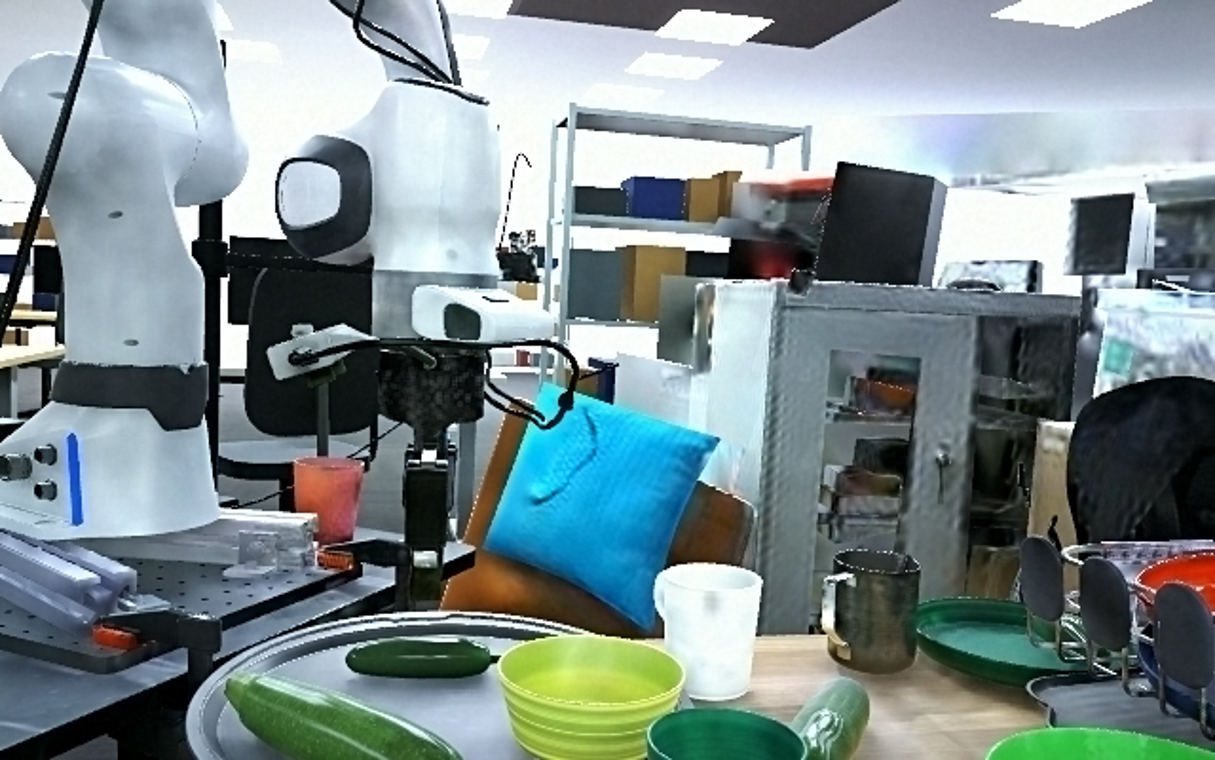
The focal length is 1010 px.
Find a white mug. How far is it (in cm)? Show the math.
Pixel: (726, 622)
Edge pixels: (709, 564), (709, 701)
Size in the image = 701 - 564 = 137 px
Real size: about 10.6 cm
Distance from the camera = focal length * real size / size in the image = 1010 * 10.6 / 137 = 78.1 cm
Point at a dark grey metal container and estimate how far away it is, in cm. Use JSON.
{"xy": [878, 605], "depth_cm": 79.0}
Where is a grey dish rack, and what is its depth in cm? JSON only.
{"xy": [1111, 574], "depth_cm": 63.4}
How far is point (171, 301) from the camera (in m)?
0.851
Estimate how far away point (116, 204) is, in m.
0.800
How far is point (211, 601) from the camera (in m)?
0.846
